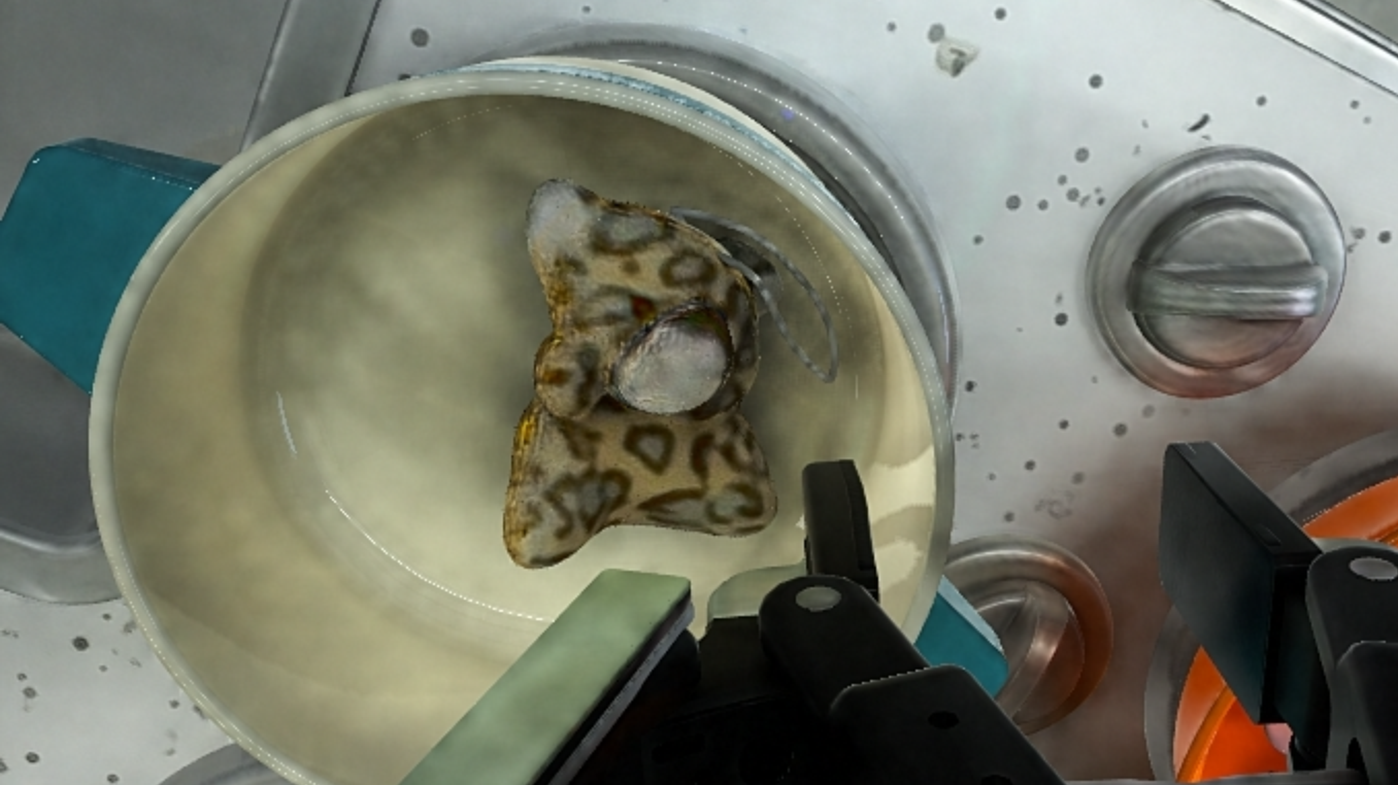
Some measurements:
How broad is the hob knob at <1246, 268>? Close to 1.4 inches.
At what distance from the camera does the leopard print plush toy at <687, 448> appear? Close to 8.6 inches.
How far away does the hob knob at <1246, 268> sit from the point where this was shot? Its depth is about 9.6 inches.
